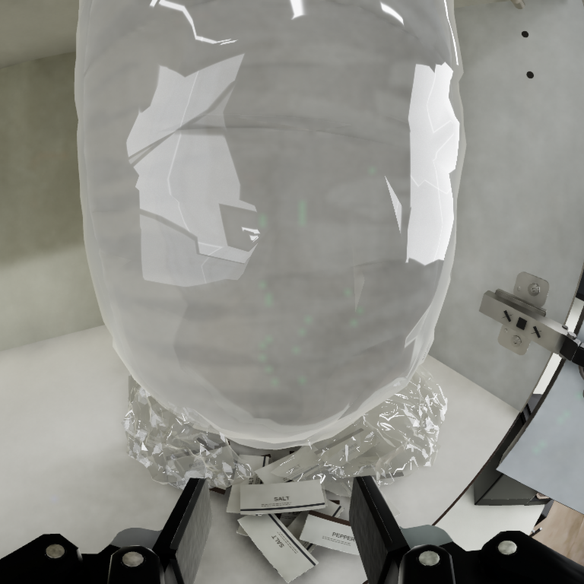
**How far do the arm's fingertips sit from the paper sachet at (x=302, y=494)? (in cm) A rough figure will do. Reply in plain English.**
It's 4cm.

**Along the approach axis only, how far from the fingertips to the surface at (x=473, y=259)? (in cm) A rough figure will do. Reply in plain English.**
10cm ahead.

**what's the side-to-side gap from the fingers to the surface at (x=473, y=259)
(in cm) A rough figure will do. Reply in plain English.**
For the surface at (x=473, y=259): 14cm right.

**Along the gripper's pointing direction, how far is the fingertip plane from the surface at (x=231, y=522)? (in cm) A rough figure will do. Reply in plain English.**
3cm in the pointing direction.

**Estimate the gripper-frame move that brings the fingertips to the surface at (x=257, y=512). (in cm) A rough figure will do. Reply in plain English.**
You'd move 1cm left, 3cm down and 2cm forward.

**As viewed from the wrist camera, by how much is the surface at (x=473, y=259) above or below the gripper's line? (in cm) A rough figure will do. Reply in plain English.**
Approximately 10cm up.

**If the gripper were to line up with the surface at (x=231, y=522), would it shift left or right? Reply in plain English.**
Left, judging by the image.

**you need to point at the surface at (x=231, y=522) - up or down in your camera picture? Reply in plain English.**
Go down to aim at the surface at (x=231, y=522).

